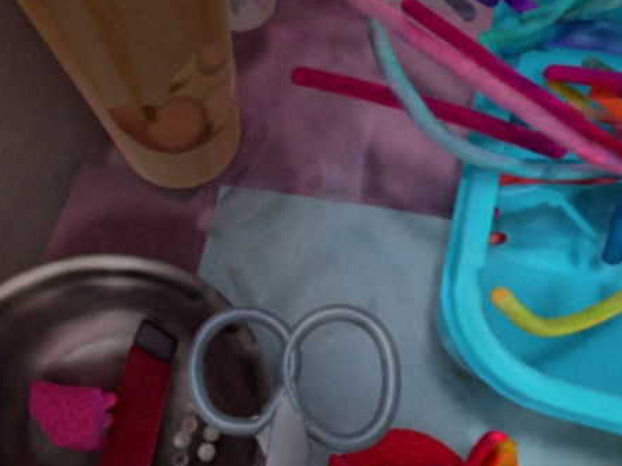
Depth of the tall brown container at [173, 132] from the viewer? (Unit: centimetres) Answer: 19.4 cm
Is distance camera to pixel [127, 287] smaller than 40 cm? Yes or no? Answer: yes
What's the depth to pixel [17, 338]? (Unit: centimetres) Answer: 17.5 cm
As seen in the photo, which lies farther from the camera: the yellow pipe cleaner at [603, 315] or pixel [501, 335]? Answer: pixel [501, 335]
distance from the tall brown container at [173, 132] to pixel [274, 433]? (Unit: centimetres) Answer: 14.9 cm
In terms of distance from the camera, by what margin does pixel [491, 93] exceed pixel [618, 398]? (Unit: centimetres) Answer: 2.6 cm
